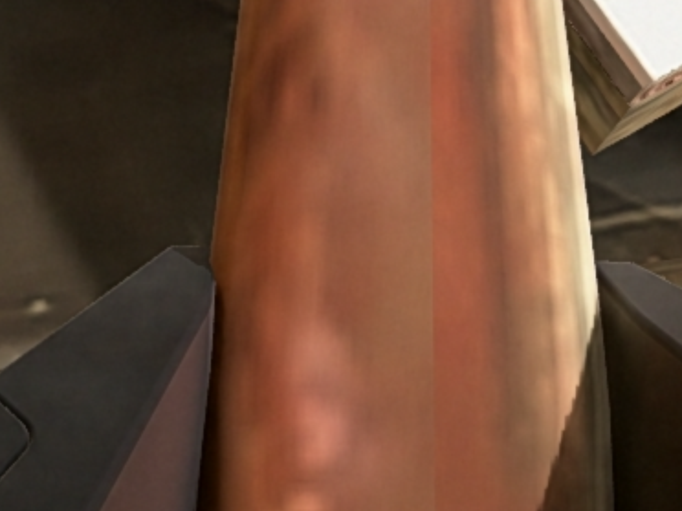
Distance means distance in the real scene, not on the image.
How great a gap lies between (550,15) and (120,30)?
15.7 centimetres

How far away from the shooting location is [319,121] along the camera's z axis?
0.098 meters

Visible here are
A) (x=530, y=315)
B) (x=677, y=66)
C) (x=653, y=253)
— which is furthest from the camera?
(x=653, y=253)

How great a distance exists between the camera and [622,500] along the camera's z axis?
0.099 m

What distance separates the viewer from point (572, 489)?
0.095 metres

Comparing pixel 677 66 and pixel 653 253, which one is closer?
pixel 677 66

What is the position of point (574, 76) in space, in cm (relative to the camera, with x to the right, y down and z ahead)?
(3.4, -2.6, 19.0)

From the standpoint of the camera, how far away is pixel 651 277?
0.345 ft

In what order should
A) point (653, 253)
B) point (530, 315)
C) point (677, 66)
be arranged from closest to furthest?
point (530, 315)
point (677, 66)
point (653, 253)

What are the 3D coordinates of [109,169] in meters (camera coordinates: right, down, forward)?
(-0.044, -0.016, 0.242)

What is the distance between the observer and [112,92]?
9.68 inches

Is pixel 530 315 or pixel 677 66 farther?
pixel 677 66

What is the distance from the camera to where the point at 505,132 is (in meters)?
0.100

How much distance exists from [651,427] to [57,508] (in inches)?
1.88

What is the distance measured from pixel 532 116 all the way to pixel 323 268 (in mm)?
21

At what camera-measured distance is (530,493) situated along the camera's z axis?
3.65 inches

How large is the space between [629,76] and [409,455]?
0.323ft

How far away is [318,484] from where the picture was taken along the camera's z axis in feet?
0.297

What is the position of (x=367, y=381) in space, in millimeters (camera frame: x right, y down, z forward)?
(2, 9, 92)

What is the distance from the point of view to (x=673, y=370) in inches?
3.54

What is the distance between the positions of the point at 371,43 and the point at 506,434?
3.1cm
